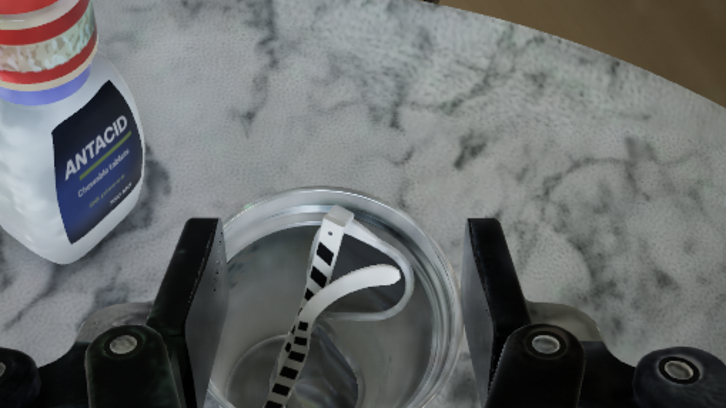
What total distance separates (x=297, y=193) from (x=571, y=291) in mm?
204

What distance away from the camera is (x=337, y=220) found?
287 millimetres

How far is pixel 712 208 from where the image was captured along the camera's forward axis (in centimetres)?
47.4

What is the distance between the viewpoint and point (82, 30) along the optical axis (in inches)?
10.36

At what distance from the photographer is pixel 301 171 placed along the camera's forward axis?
0.436 metres

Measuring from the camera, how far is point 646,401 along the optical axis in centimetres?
11.4

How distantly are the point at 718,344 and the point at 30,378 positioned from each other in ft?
1.314

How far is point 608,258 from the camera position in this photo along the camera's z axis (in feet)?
1.456

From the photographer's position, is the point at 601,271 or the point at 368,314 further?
the point at 601,271

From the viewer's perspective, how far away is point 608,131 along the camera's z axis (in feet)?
1.607

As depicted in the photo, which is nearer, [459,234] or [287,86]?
[459,234]

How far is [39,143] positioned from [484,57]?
0.967 ft

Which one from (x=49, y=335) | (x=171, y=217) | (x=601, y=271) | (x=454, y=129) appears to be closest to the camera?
(x=49, y=335)

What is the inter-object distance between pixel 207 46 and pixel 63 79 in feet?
0.664

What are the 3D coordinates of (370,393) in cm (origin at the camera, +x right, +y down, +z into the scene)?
(0.3, 8.7, 36.1)

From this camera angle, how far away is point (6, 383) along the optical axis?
11.3 centimetres

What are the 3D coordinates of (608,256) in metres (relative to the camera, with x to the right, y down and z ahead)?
(0.139, 0.030, 0.445)
